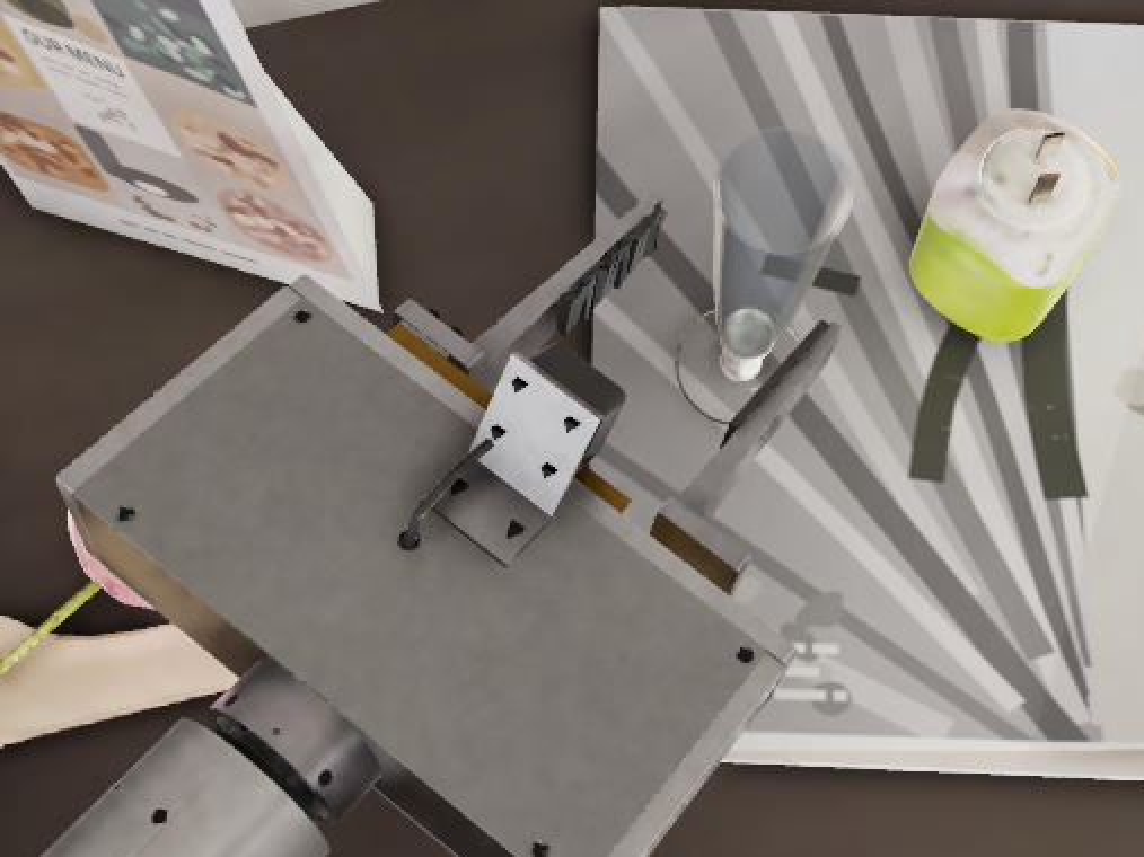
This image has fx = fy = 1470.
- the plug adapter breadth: 54mm.
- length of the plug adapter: 79mm.
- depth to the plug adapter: 470mm.
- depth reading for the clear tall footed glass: 433mm.
